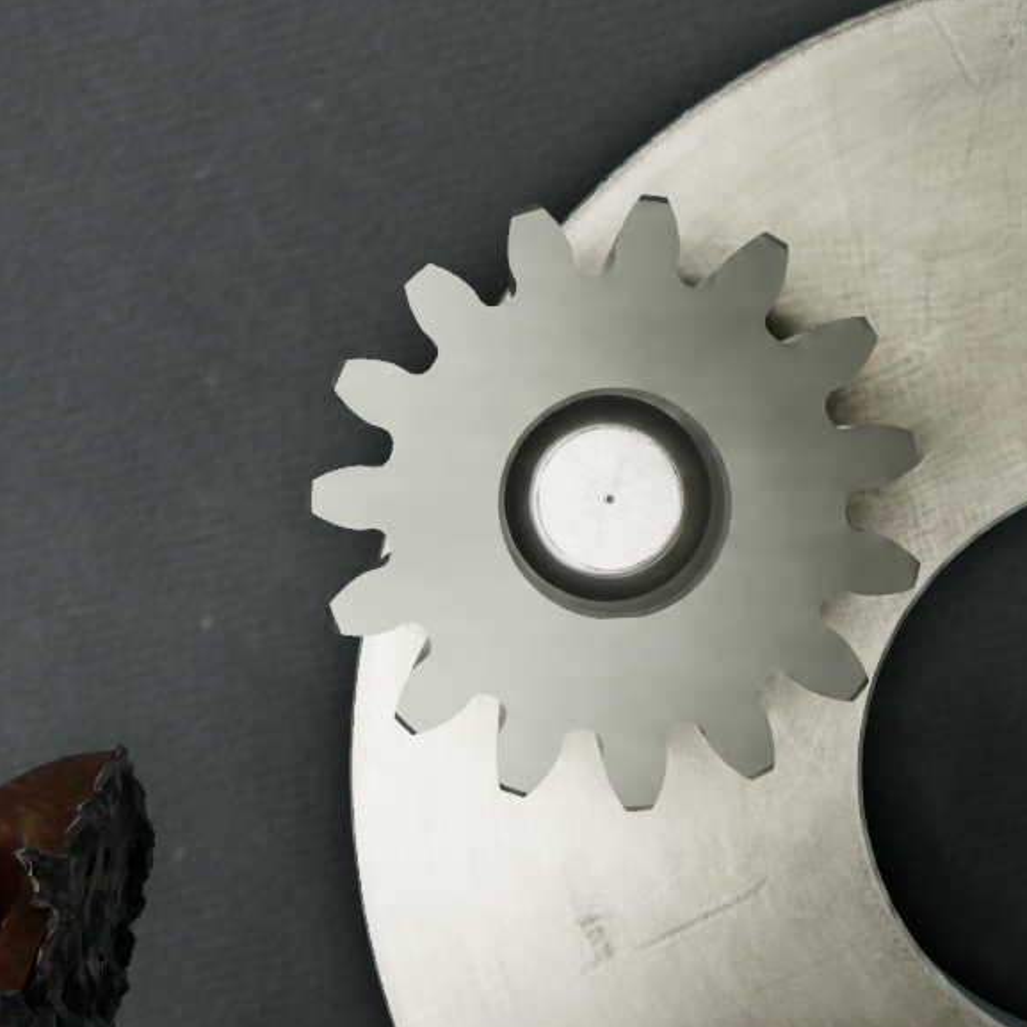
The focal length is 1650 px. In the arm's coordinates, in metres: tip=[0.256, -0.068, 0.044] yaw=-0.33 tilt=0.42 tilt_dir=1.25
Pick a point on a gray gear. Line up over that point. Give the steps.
Gray gear: at (760, 508)
Where the gripper would land: (592, 755)
Gap right in the image ≈ 0.011 m
Gap up in the image ≈ 0.022 m
Image right, in the arm's axes = (cos(yaw), sin(yaw)) = (cos(-0.33), sin(-0.33)) = (0.946, -0.324)
Image up, in the arm's axes = (-sin(yaw), cos(yaw)) = (0.324, 0.946)
Move = gap right · image right + gap up · image up = 0.011 · (0.946, -0.324) + 0.022 · (0.324, 0.946) = (0.018, 0.017) m
Goal = tip + move = (0.256, -0.068) + (0.018, 0.017) = (0.274, -0.051) m
Distance to move = √(0.018² + 0.017²) = 0.025 m
Lined up to begin with (within 0.02 m)? 0.025 ≥ 0.02, so no
